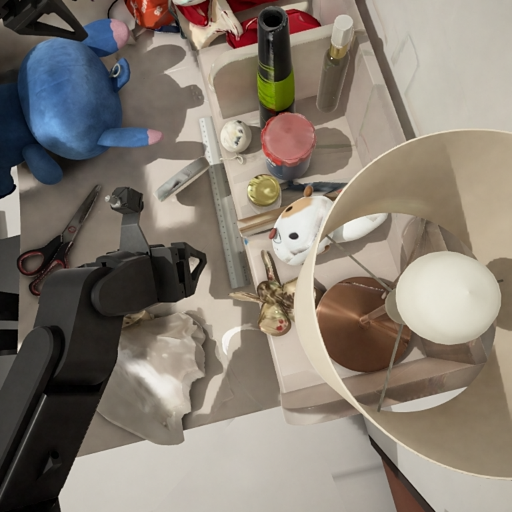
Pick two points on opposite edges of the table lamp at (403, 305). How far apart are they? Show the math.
Actual size ≈ 16.2 cm
Edges: (403, 142), (403, 446)
Apparent size = 446 − 142 = 304 px
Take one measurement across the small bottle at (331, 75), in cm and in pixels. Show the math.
Actual size ≈ 3.0 cm
Edges: (320, 74), (344, 78)
Apparent size = √((344 − 320)² + (78 − 74)²) = 24 px
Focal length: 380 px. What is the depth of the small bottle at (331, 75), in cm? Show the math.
Distance from the camera = focal length × actual size / apparent size = 380 × 3.0 / 24 = 47.5 cm
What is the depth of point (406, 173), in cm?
24.8
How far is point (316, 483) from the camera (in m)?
1.24
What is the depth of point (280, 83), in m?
0.42
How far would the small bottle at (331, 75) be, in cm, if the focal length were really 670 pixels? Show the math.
Distance from the camera = focal length × actual size / apparent size = 670 × 3.0 / 24 = 83.8 cm
